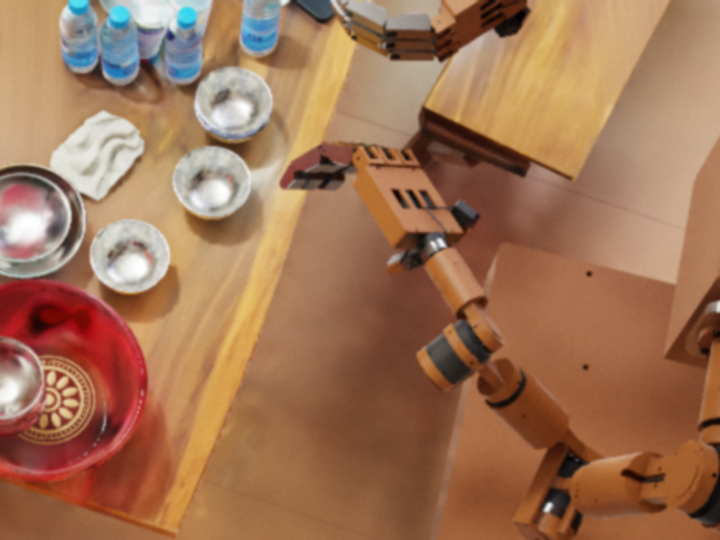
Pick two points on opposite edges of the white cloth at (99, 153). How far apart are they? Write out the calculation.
Actual size ~ 10.2 cm
Edges: (74, 131), (123, 174)
Size in the image = sqrt((123 - 74)**2 + (174 - 131)**2) = 65 px
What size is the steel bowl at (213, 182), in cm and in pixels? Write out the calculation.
Actual size ~ 11.5 cm
Edges: (185, 154), (238, 208)
Size in the image = sqrt((238 - 185)**2 + (208 - 154)**2) = 76 px
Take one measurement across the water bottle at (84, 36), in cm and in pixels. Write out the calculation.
Actual size ~ 5.6 cm
Edges: (61, 36), (97, 36)
Size in the image = 97 - 61 = 36 px
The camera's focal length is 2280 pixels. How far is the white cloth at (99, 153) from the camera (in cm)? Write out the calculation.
Distance from the camera = focal length * actual size / size in the image = 2280 * 10.2 / 65 = 357.8 cm
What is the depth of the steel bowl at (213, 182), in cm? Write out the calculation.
Distance from the camera = focal length * actual size / size in the image = 2280 * 11.5 / 76 = 345.0 cm
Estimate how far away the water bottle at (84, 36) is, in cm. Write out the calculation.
Distance from the camera = focal length * actual size / size in the image = 2280 * 5.6 / 36 = 354.7 cm
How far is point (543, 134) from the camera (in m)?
3.91
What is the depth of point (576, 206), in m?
4.42
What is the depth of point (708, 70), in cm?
457.7
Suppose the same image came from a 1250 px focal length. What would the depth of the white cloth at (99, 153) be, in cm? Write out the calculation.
Distance from the camera = focal length * actual size / size in the image = 1250 * 10.2 / 65 = 196.2 cm
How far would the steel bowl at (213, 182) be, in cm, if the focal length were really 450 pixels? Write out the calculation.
Distance from the camera = focal length * actual size / size in the image = 450 * 11.5 / 76 = 68.1 cm
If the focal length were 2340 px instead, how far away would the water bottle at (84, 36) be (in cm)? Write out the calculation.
Distance from the camera = focal length * actual size / size in the image = 2340 * 5.6 / 36 = 364.0 cm
